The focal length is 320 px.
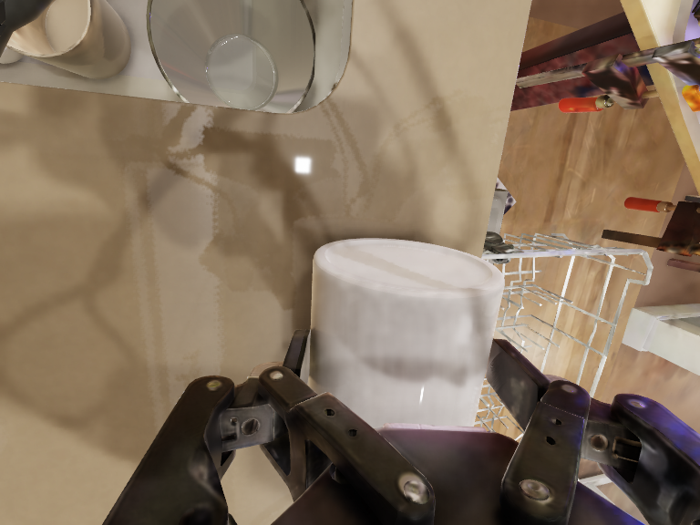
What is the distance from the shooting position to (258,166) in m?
0.155

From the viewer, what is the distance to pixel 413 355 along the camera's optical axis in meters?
0.111

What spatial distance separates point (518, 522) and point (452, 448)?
0.022 m

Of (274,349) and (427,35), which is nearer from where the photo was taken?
(427,35)

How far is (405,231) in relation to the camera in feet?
0.610

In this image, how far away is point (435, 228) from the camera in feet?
0.625

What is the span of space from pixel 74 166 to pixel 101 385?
109 mm

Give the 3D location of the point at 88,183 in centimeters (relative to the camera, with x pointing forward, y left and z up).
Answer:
(13.9, 11.3, 3.4)

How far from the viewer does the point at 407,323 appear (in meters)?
0.108

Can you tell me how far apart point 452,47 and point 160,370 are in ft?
0.743

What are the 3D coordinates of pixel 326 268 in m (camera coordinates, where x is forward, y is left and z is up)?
(0.122, 0.009, -0.002)

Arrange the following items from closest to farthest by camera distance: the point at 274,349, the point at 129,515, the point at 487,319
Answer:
the point at 129,515
the point at 487,319
the point at 274,349

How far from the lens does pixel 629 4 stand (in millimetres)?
342

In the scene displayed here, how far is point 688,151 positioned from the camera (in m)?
0.426

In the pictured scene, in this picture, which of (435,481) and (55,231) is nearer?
(435,481)

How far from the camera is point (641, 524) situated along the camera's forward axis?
6.7cm

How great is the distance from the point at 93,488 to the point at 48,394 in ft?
0.215

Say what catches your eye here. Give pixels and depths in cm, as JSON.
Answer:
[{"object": "dishwasher rack", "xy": [501, 252], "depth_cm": 40.7}]
